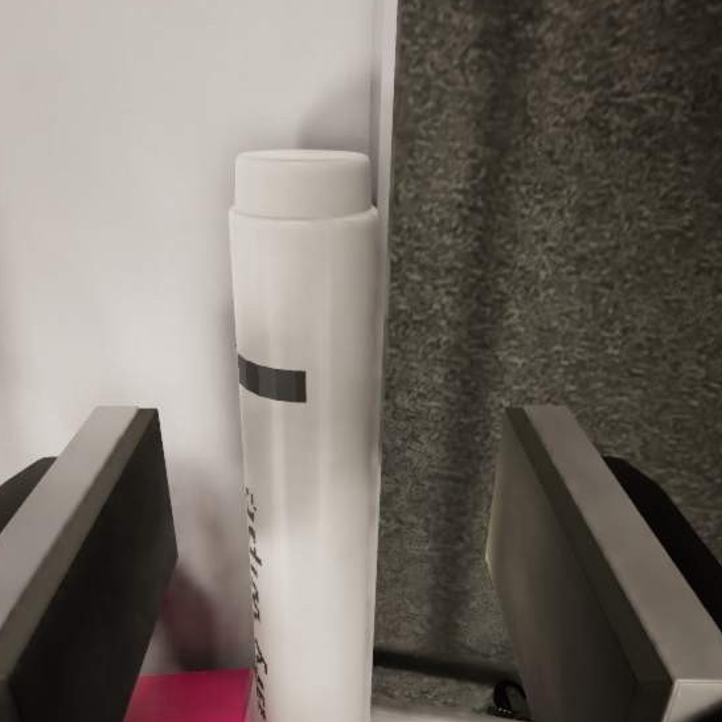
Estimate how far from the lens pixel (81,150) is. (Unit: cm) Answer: That's 7.2 cm.
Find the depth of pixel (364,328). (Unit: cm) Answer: Looks like 6.4 cm.
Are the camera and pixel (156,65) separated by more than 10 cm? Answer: nope
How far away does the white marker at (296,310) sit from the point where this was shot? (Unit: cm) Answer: Around 5.9 cm.
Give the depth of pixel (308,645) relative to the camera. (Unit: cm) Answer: Maybe 7.5 cm.
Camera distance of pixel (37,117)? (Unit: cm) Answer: Roughly 7.2 cm from the viewpoint.
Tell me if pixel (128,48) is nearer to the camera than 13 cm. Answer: yep
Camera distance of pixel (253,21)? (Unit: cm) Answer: That's 6.4 cm.
